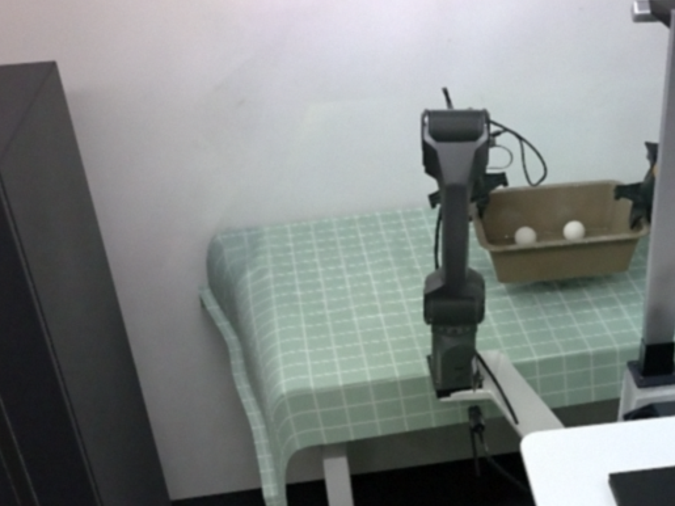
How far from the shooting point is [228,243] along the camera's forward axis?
2.240m

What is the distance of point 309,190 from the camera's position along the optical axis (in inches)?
88.34

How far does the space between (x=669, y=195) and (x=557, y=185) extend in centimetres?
51.5

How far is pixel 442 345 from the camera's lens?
1.615 m

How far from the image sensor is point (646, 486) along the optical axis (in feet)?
4.271

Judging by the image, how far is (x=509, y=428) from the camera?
2.593 m

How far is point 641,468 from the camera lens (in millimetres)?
1361

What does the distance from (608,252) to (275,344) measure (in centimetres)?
61.1

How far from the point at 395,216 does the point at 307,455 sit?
0.701 m

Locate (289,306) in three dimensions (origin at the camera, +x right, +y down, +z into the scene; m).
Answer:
(-0.089, 0.100, 1.968)

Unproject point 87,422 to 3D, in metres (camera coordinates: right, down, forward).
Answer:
(-0.429, 0.295, 1.846)

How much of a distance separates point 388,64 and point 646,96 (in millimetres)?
554

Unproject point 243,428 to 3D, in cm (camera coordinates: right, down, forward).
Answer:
(-22.6, 42.1, 253.0)

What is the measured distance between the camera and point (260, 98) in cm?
214.2

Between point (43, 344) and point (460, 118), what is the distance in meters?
0.741

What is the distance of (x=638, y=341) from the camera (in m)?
1.758

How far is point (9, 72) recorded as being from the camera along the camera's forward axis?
75.27 inches
